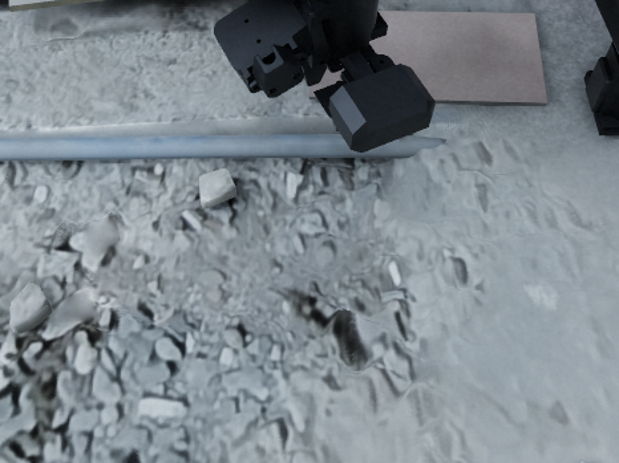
**How far does the camera sit from the blue pipe at (272, 146)?**
785 mm

**Looking at this photo, would you say pixel (397, 337) is nearer to the camera than pixel (440, 31)? Yes or no?**
yes

**what's the real distance the blue pipe at (272, 146) to pixel (81, 462)**
293 mm

**Let me know the depth of pixel (81, 462).**
665 mm

**Estimate depth: pixel (302, 382).**
704 mm

**Roughly how far is pixel (408, 429) from pixel (397, 337) in the actual scene?**
68 mm

**what is distance of pixel (408, 429) to the camera**
694 mm

